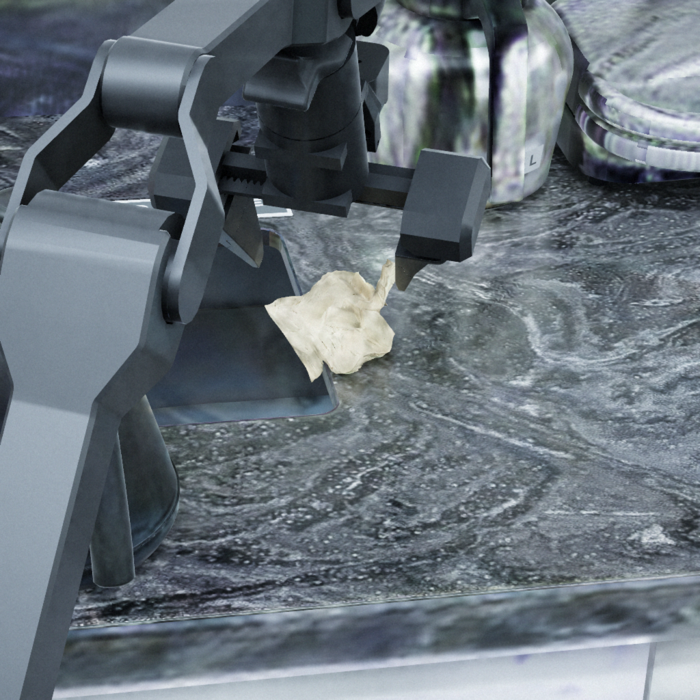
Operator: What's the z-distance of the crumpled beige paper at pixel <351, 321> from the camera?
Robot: 1.39 m
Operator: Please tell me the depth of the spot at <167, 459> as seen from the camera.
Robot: 1.22 m
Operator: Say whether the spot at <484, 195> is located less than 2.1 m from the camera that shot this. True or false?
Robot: true
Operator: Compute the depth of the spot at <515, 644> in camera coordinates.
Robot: 1.22 m
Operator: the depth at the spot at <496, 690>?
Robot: 1.25 m
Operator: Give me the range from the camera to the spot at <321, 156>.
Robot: 1.23 m
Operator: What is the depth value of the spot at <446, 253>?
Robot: 1.27 m
